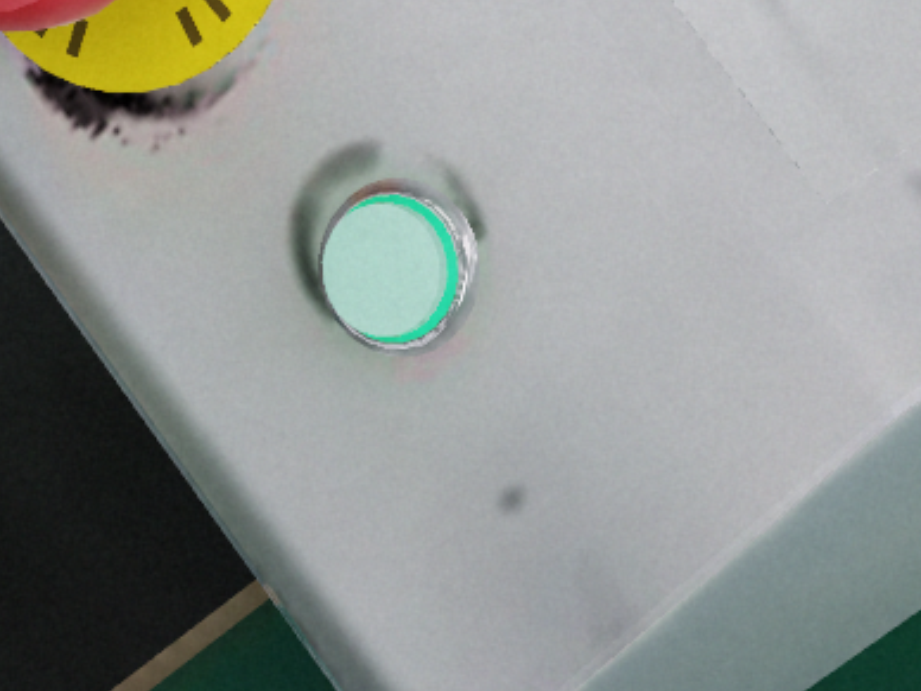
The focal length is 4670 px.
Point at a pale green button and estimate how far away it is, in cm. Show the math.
Location: (361, 267)
Edges: (384, 202), (384, 336)
Apparent size = 336 - 202 = 134 px
Actual size: about 1.3 cm
Distance = focal length * actual size / apparent size = 4670 * 1.3 / 134 = 45.3 cm
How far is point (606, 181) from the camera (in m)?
0.455
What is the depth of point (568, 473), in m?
0.459
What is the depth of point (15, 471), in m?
1.358
